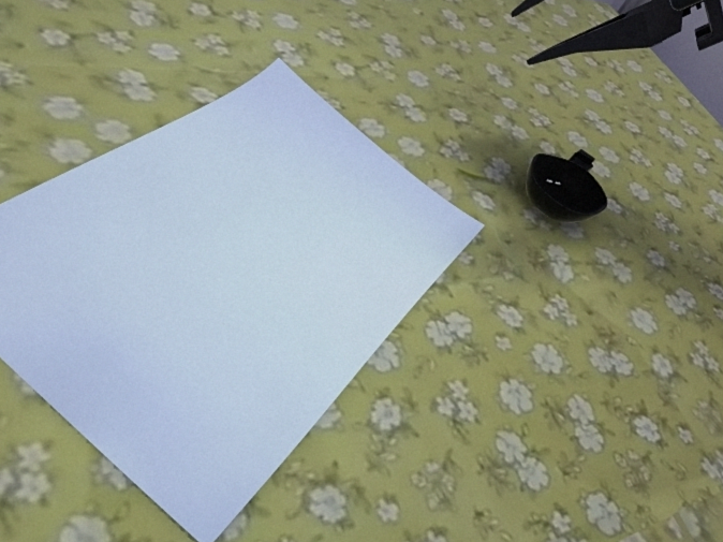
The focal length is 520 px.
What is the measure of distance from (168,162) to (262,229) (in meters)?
0.076

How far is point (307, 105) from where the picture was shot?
0.416 m

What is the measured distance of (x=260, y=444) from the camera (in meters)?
0.247

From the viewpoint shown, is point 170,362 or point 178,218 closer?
point 170,362

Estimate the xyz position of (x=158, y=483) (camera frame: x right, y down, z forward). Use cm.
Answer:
(-9.2, 9.6, 22.0)

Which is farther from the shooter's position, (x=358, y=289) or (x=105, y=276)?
(x=358, y=289)

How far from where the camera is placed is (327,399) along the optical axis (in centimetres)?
27.6

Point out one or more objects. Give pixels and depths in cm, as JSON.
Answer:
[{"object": "black rounded container", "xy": [560, 178], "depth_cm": 48.0}]

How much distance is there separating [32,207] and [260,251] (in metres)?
0.130

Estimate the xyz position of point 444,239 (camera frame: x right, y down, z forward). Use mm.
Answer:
(58, -21, 385)

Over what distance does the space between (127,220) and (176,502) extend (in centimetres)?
16.6

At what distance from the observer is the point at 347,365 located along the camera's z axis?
0.293 m

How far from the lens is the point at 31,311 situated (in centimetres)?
24.6

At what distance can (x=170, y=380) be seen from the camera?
25.1 cm

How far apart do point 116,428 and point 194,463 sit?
0.131 feet

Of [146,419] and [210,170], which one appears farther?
[210,170]

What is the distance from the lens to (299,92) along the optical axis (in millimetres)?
420

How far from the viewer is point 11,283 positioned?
0.251 meters
